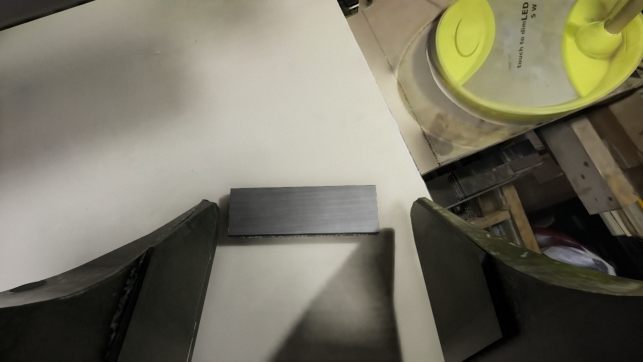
> how far forward must the claw go to be level with pixel (67, 210)
Report lengths in centimetres.
about 1.1 cm
> how far forward must the claw go to be level with pixel (31, 85)
Report lengths in centimetres.
about 7.8 cm
> how far forward must the claw go to be level with pixel (185, 33)
Report lengths in centimetres.
about 10.7 cm
> Lateral offset direction of pixel (67, 210) relative to the TCP: left or right?
left
> Check whether pixel (31, 85) lies right of the TCP. (yes/no)
no
> left or right for pixel (185, 33)
left
